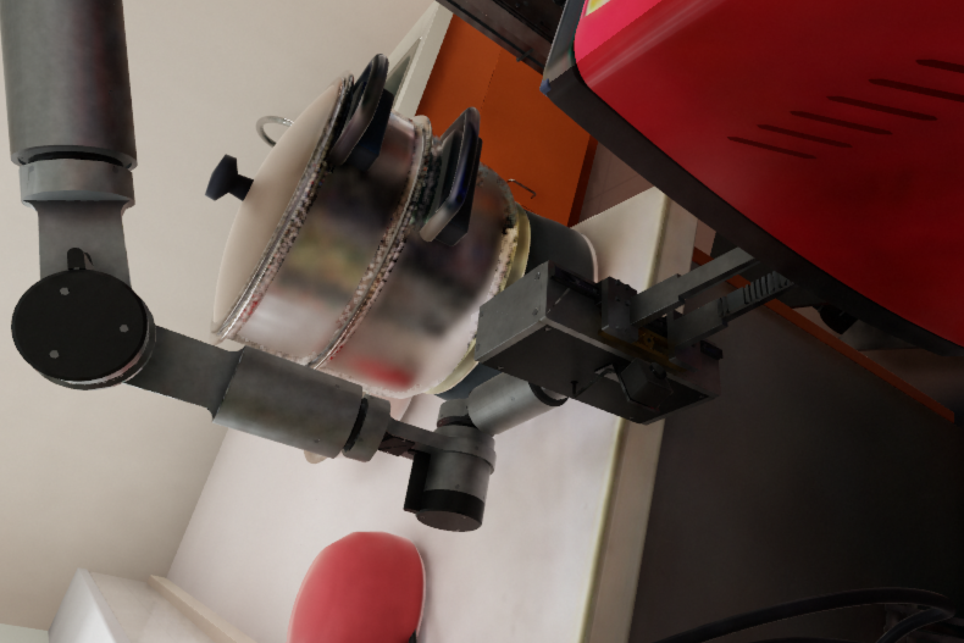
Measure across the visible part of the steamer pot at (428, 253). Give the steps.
Real size ≈ 26.9 cm
Edge pixels: (375, 393), (483, 143)
Size in the image = √((483 − 375)² + (393 − 143)²) = 272 px
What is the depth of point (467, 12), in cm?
100.8
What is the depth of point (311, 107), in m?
0.66
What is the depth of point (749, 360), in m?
0.80
